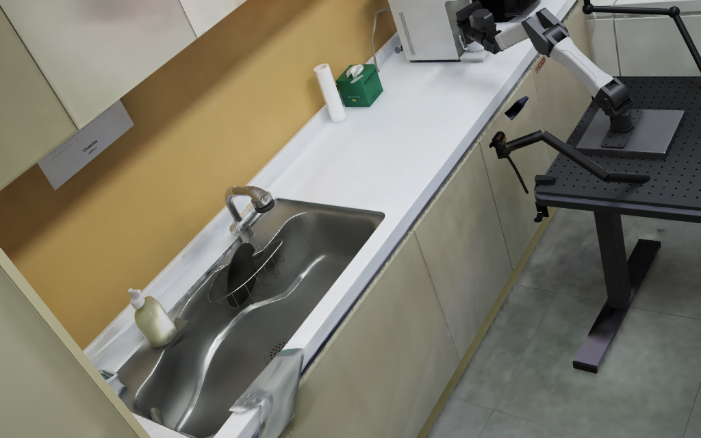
[request] 0.3 feet of clearance, enough for the green tissue box located at (360, 78)? True or false?
[reply] False.
[request] Which is nearest the camera out of the white paper towel roll located at (336, 114) and the grey cloth located at (278, 415)? Tell me briefly.
[reply] Going with the grey cloth.
[request] Width of the soap bottle located at (150, 307) please. Tell me briefly.
[reply] Just about 0.3 feet.
[request] What's the distance from my viewpoint to the faucet located at (241, 226)? Answer in a sentence.
[reply] I'd estimate 7.5 feet.
[request] How far into the scene is the soap bottle located at (150, 307), counting from the camera? Answer in a sentence.
[reply] Its depth is about 6.6 feet.
